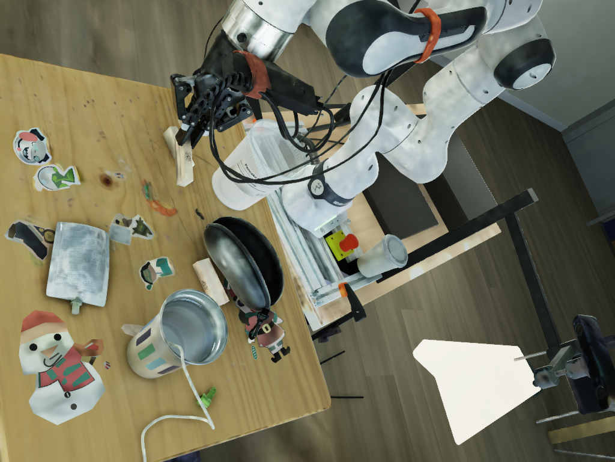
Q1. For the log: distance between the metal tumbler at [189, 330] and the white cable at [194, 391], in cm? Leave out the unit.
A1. 12.5

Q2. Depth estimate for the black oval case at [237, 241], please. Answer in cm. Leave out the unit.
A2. 87.4

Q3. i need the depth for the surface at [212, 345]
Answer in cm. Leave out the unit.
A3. 73.2

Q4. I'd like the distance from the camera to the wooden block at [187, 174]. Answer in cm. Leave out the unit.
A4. 82.7

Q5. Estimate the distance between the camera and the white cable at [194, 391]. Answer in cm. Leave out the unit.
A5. 66.0

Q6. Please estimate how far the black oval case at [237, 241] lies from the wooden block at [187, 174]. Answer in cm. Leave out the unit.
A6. 12.6

